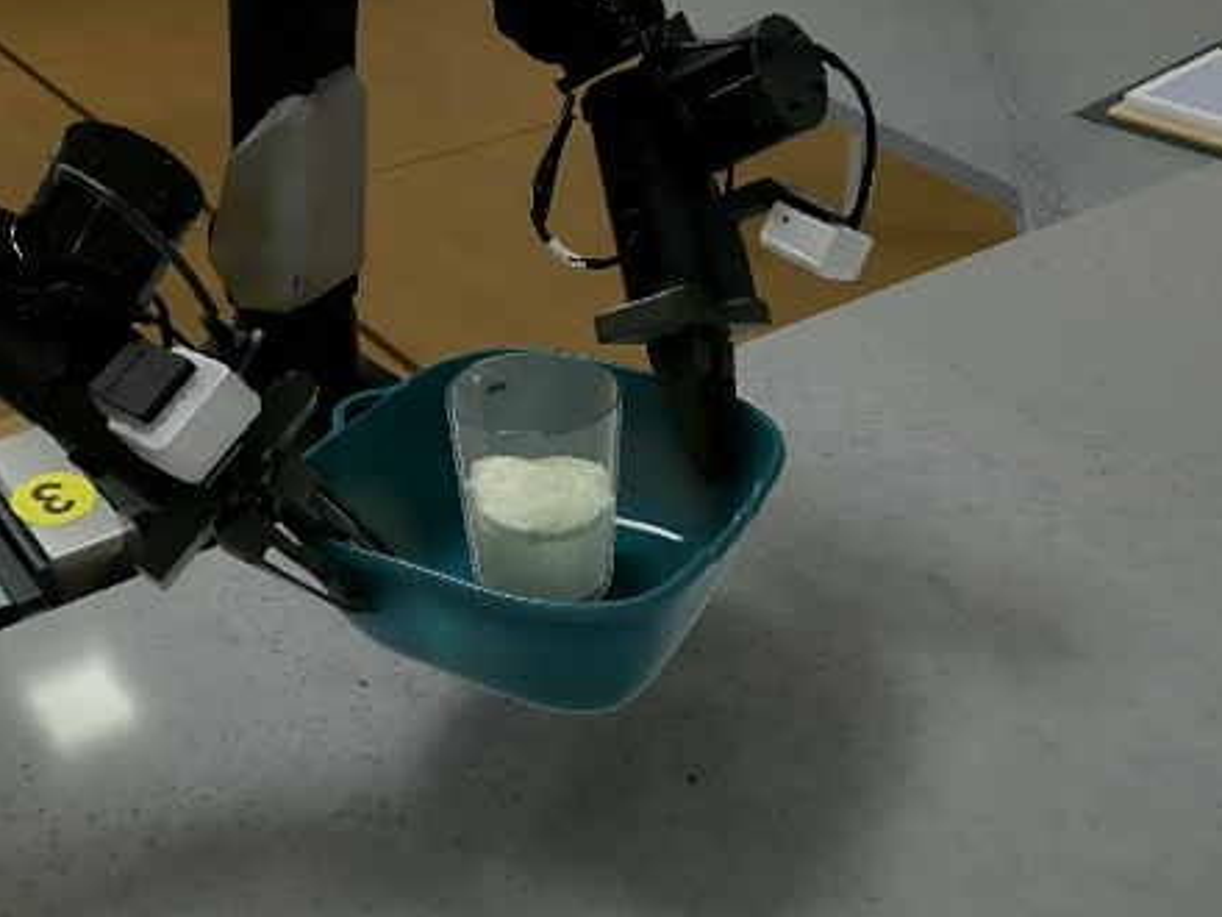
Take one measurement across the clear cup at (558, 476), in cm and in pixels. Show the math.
Real span ≈ 7.3 cm
Edge pixels: (458, 476), (615, 476)
Apparent span = 615 - 458 = 157 px
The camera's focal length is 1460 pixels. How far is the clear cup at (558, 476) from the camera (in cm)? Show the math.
Depth = focal length · real span / apparent span = 1460 · 7.3 / 157 = 67.9 cm
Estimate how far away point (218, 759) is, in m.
0.735
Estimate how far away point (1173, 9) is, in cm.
178.3
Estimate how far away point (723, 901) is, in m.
0.671
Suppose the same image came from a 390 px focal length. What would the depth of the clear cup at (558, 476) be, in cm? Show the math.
Depth = focal length · real span / apparent span = 390 · 7.3 / 157 = 18.1 cm
